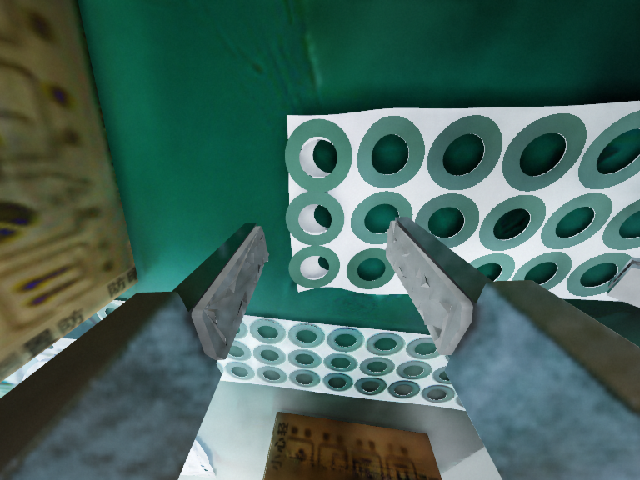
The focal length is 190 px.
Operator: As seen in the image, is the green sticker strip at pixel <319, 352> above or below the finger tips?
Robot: below
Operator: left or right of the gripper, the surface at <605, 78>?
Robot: right
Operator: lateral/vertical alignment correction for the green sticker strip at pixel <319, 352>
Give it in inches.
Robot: left by 0.1 / down by 5.4
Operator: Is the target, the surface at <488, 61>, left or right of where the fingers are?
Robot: right
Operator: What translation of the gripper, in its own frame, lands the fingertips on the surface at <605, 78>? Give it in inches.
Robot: right by 4.5 / up by 2.2 / forward by 1.5
